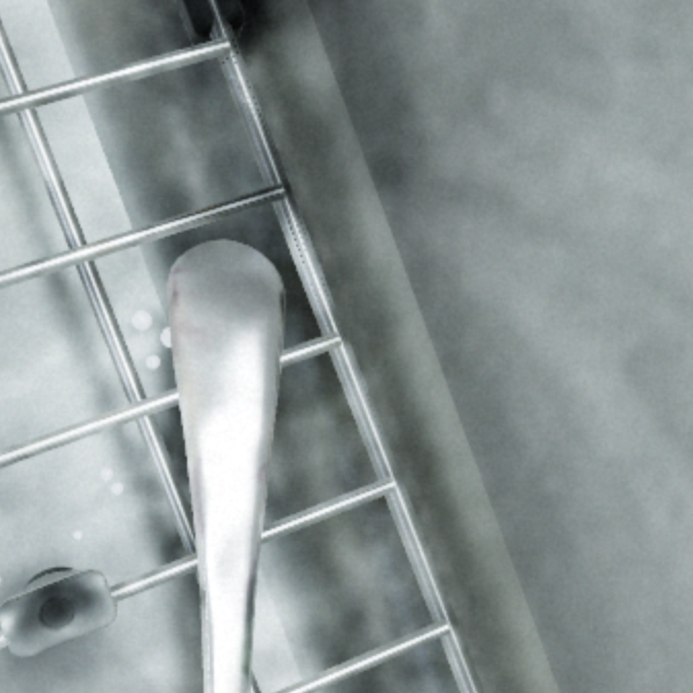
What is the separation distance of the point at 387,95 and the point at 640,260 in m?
0.064

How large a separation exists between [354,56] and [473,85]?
0.125 feet

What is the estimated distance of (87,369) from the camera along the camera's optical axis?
0.220 metres

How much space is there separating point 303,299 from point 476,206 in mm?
59

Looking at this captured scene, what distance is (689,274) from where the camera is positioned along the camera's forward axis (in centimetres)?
12.7

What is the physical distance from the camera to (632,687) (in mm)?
170

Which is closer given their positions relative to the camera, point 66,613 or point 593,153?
point 593,153

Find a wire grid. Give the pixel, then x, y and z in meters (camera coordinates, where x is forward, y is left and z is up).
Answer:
(202, 7), at (0.210, 0.025, 0.058)

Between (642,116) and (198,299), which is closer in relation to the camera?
(642,116)

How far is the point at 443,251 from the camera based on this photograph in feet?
0.603

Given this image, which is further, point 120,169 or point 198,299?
point 120,169

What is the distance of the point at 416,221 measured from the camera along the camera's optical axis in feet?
0.622

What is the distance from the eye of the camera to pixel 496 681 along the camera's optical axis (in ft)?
0.686

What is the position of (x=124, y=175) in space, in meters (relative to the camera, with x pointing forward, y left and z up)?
(0.225, 0.042, 0.032)

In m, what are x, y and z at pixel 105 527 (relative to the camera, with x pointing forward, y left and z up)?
(0.217, 0.045, -0.034)

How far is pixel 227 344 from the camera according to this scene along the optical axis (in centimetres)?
19.8

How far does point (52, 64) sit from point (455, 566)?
11.9cm

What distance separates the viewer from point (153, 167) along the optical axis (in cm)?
22.6
